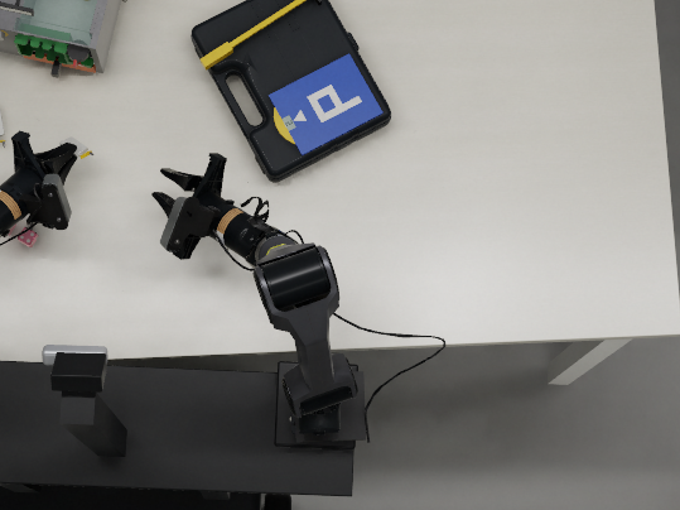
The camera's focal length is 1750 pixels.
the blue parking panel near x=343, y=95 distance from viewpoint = 9 ft
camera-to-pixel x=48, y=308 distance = 9 ft
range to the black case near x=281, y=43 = 9 ft
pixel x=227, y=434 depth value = 9 ft
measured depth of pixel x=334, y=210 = 9 ft
